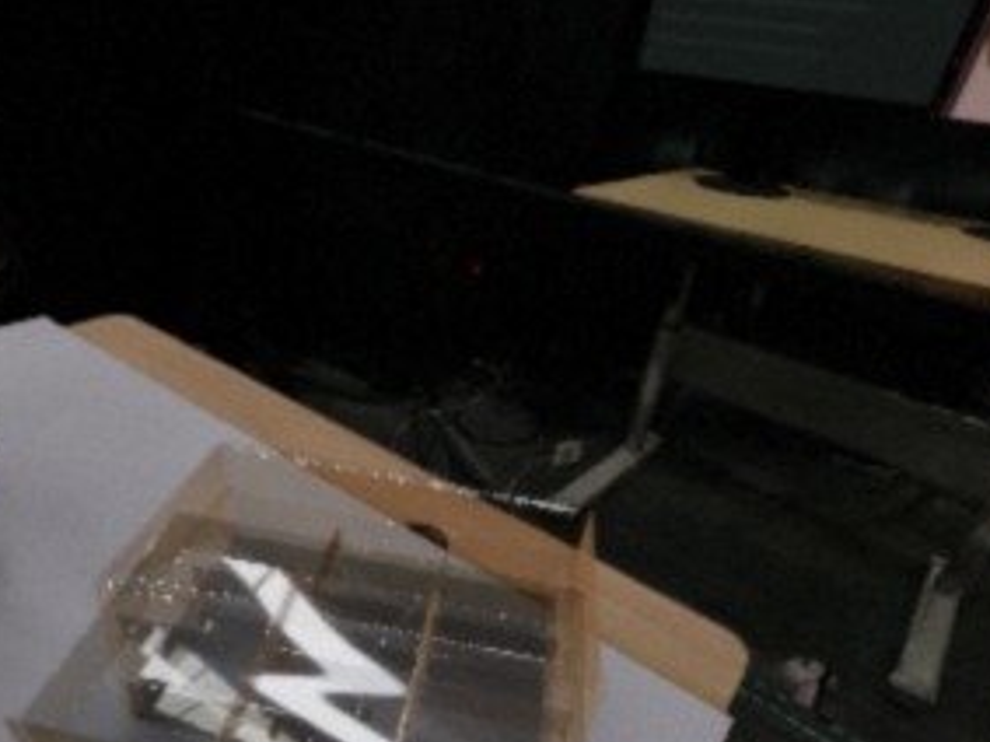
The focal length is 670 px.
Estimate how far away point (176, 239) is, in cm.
203.0
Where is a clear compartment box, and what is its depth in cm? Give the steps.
Position in the image: (243, 652)
Opposite edges: (98, 608), (597, 704)
Size in the image = √((597 - 98)² + (704 - 608)²) = 508 px
Actual size ≈ 22.6 cm
Distance from the camera = focal length · actual size / size in the image = 670 · 22.6 / 508 = 29.8 cm
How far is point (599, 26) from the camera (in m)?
1.59
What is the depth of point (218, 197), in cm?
162.4
